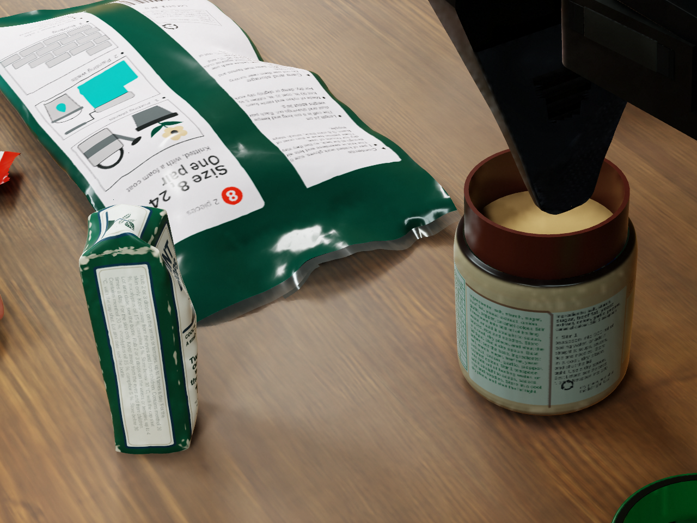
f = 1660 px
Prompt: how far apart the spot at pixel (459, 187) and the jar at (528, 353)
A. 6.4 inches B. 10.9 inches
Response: A.

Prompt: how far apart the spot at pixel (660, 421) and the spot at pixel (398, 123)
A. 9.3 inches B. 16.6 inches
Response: A.

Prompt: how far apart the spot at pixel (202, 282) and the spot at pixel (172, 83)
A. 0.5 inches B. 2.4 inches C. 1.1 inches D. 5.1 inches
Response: D.

